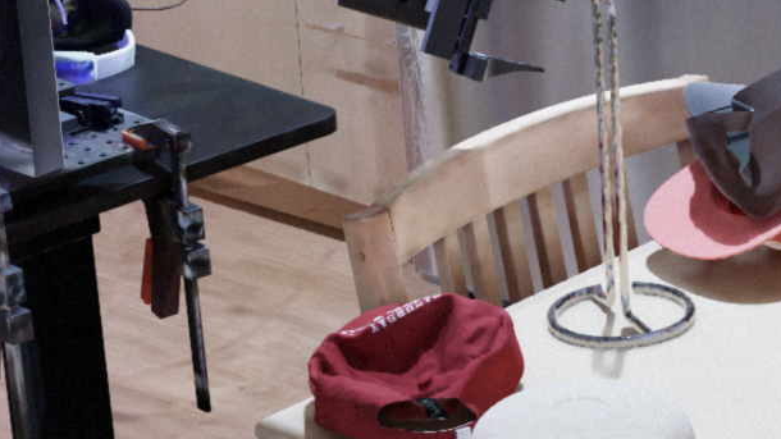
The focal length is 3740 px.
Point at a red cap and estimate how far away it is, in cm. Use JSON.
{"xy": [400, 347], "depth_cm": 316.8}
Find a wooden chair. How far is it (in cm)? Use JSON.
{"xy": [499, 175], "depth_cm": 346.6}
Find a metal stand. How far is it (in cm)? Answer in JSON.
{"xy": [608, 256], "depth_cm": 329.5}
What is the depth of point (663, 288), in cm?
334.6
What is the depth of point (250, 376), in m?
5.229
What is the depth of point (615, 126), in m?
3.222
